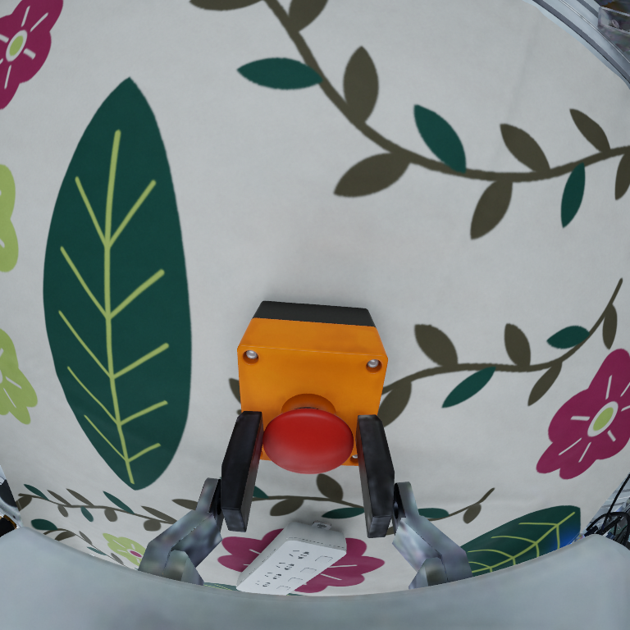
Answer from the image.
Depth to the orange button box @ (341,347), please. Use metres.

0.152 m

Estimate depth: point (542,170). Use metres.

0.165 m

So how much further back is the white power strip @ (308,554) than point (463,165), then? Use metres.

0.117 m

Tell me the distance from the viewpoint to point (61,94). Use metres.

0.146 m

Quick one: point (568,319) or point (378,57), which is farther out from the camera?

Point (568,319)

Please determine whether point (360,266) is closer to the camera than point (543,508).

Yep

